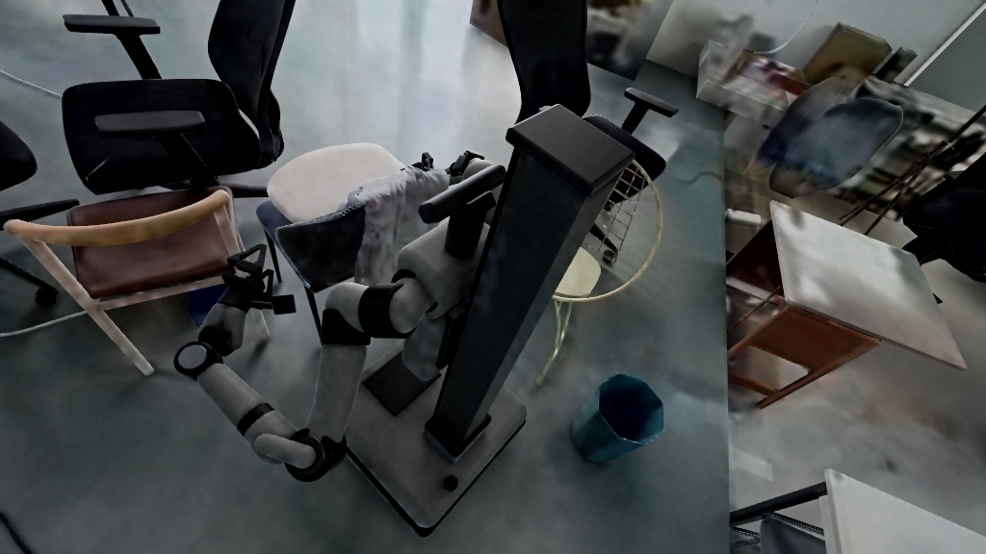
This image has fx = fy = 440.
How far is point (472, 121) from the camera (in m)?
2.695
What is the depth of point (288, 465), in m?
0.747
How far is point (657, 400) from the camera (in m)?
1.453
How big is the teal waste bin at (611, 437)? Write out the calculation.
Physical span ~ 33.3 cm
Opposite edges: (578, 448), (653, 391)
Apparent span = sqrt((653 - 578)**2 + (448 - 391)**2) = 94 px
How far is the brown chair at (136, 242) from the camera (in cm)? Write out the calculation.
Physical span ~ 44.4 cm
Opposite edges: (76, 300), (193, 188)
Apparent span = sqrt((193 - 76)**2 + (300 - 188)**2) = 162 px
Depth = focal length * physical span / apparent span = 440 * 44.4 / 162 = 120.6 cm
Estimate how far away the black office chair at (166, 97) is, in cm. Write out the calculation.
Physical span ~ 72.4 cm
Opposite edges: (61, 96), (277, 99)
Apparent span = sqrt((277 - 61)**2 + (99 - 96)**2) = 216 px
Depth = focal length * physical span / apparent span = 440 * 72.4 / 216 = 147.5 cm
